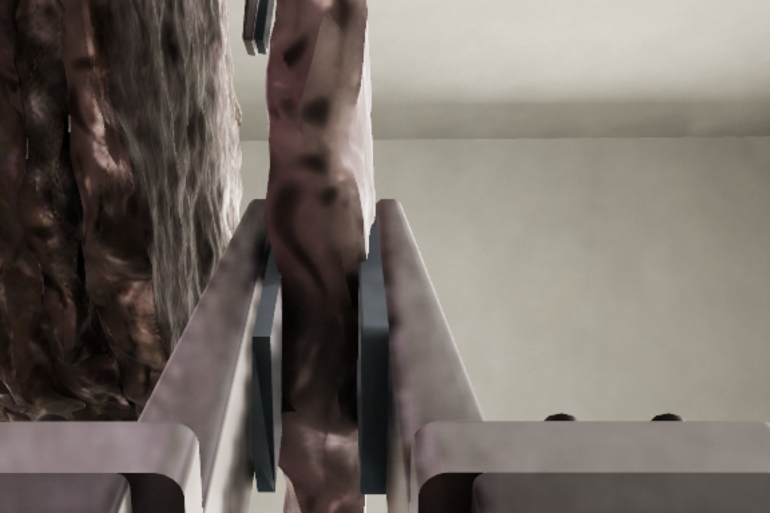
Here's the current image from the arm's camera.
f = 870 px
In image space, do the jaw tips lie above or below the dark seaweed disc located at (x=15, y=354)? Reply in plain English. In the camera image, the jaw tips are above the dark seaweed disc located at (x=15, y=354).
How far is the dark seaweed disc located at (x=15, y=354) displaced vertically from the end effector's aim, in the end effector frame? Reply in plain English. A correction of 0.032 m down.
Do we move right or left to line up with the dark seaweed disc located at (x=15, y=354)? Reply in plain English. The answer is left.
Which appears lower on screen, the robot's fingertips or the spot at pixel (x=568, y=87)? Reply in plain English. The robot's fingertips are lower in the image.
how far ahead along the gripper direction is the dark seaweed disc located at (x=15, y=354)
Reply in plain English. Something like 0.029 m.
